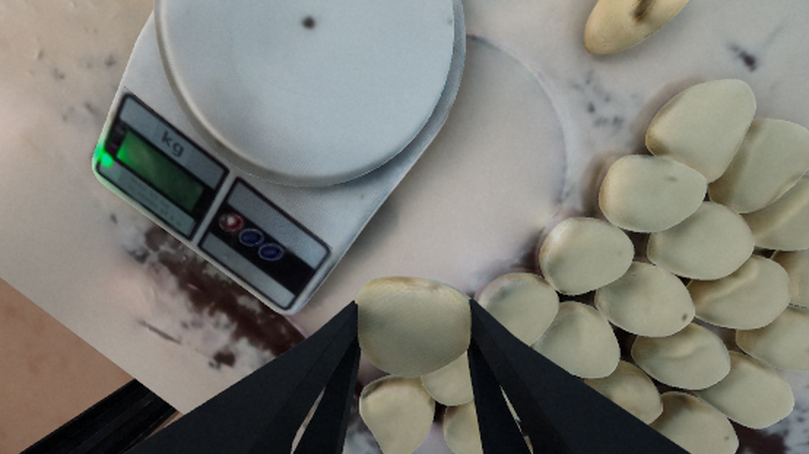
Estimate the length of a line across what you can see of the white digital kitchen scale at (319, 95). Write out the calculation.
Actual span ≈ 16.6 cm
Edge pixels: (131, 54), (424, 150)
Span in the image = √((424 − 131)² + (150 − 54)²) = 308 px
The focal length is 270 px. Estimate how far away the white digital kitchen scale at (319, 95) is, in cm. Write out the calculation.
Depth = focal length × actual span / span in the image = 270 × 16.6 / 308 = 14.6 cm
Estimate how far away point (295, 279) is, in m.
0.171
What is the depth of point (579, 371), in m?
0.170
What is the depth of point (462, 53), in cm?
14.3
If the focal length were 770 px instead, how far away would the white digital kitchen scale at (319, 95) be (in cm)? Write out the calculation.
Depth = focal length × actual span / span in the image = 770 × 16.6 / 308 = 41.5 cm
